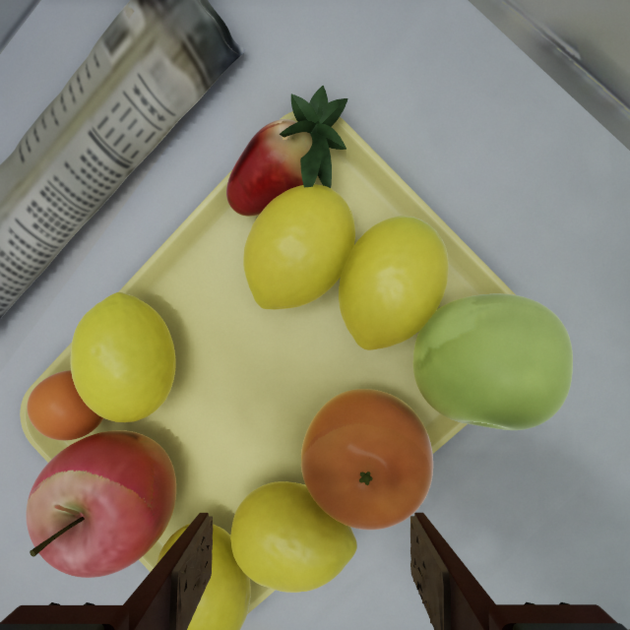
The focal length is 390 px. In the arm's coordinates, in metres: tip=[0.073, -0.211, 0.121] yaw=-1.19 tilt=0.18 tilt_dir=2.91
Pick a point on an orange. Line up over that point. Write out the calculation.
Orange: at (347, 470)
Where the gripper would land: (323, 476)
Gap right in the picture ≈ 0.013 m
Gap up in the picture ≈ 0.006 m
Picture right, in the arm's axes = (cos(yaw), sin(yaw)) = (cos(-1.19), sin(-1.19)) = (0.372, -0.928)
Picture up, in the arm's axes = (-sin(yaw), cos(yaw)) = (0.928, 0.372)
Move = gap right * picture right + gap up * picture up = 0.013 * (0.372, -0.928) + 0.006 * (0.928, 0.372) = (0.010, -0.010) m
New position = tip + move = (0.073, -0.211) + (0.010, -0.010) = (0.083, -0.221) m
Distance to move = sqrt(0.010^2 + (-0.010)^2) = 0.014 m
Lined up before the move (within 0.02 m)? 0.014 < 0.02, so yes
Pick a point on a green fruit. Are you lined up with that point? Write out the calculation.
Green fruit: at (503, 384)
Where the gripper would land: (323, 476)
Gap right in the picture ≈ 0.083 m
Gap up in the picture ≈ 0.056 m
Picture right, in the arm's axes = (cos(yaw), sin(yaw)) = (cos(-1.19), sin(-1.19)) = (0.372, -0.928)
Picture up, in the arm's axes = (-sin(yaw), cos(yaw)) = (0.928, 0.372)
Move = gap right * picture right + gap up * picture up = 0.083 * (0.372, -0.928) + 0.056 * (0.928, 0.372) = (0.083, -0.056) m
New position = tip + move = (0.073, -0.211) + (0.083, -0.056) = (0.156, -0.267) m
Distance to move = sqrt(0.083^2 + (-0.056)^2) = 0.100 m
Lined up (within 0.02 m)? 0.100 >= 0.02, so no
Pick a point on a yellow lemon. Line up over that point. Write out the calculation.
Yellow lemon: at (410, 254)
Where the gripper would land: (323, 476)
Gap right in the picture ≈ 0.043 m
Gap up in the picture ≈ 0.116 m
Picture right, in the arm's axes = (cos(yaw), sin(yaw)) = (cos(-1.19), sin(-1.19)) = (0.372, -0.928)
Picture up, in the arm's axes = (-sin(yaw), cos(yaw)) = (0.928, 0.372)
Move = gap right * picture right + gap up * picture up = 0.043 * (0.372, -0.928) + 0.116 * (0.928, 0.372) = (0.124, 0.003) m
New position = tip + move = (0.073, -0.211) + (0.124, 0.003) = (0.197, -0.208) m
Distance to move = sqrt(0.124^2 + 0.003^2) = 0.124 m
Lined up before the move (within 0.02 m)? 0.124 >= 0.02, so no
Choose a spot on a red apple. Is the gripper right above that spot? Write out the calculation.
Red apple: at (116, 490)
Where the gripper would land: (323, 476)
Gap right in the picture ≈ -0.116 m
Gap up in the picture ≈ -0.014 m
Picture right, in the arm's axes = (cos(yaw), sin(yaw)) = (cos(-1.19), sin(-1.19)) = (0.372, -0.928)
Picture up, in the arm's axes = (-sin(yaw), cos(yaw)) = (0.928, 0.372)
Move = gap right * picture right + gap up * picture up = -0.116 * (0.372, -0.928) + (-0.014) * (0.928, 0.372) = (-0.056, 0.102) m
New position = tip + move = (0.073, -0.211) + (-0.056, 0.102) = (0.017, -0.109) m
Distance to move = sqrt((-0.056)^2 + 0.102^2) = 0.116 m
Lined up (within 0.02 m)? 0.116 >= 0.02, so no
